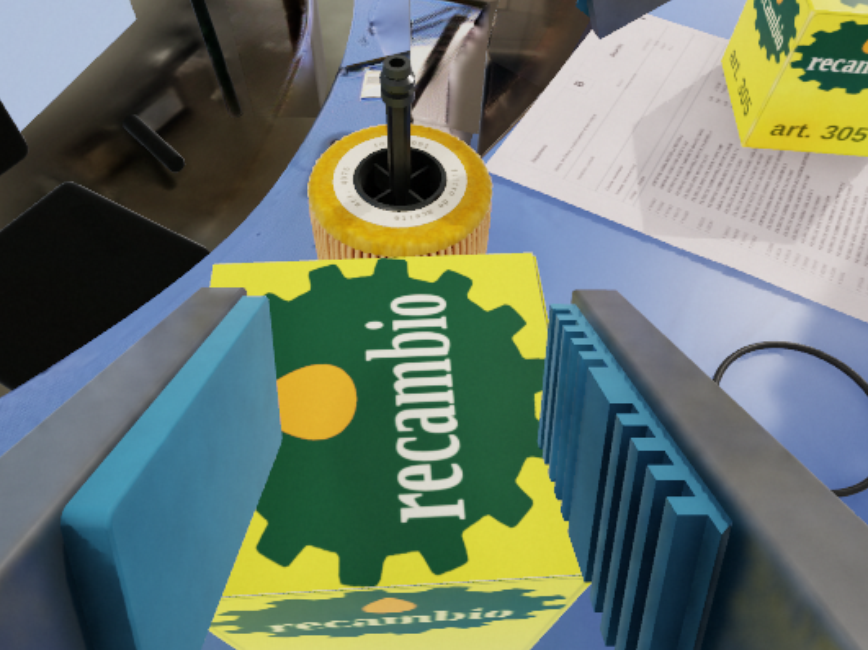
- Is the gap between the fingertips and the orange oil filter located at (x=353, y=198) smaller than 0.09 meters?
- nope
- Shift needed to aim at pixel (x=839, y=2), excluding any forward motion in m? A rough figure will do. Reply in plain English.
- The sideways and vertical offset from the gripper's axis to pixel (x=839, y=2) is 0.21 meters right and 0.07 meters up.
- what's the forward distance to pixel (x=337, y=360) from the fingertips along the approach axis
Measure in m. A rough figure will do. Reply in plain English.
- Pixel (x=337, y=360) lies ahead of the gripper tips, along the gripper axis, by 0.04 meters.
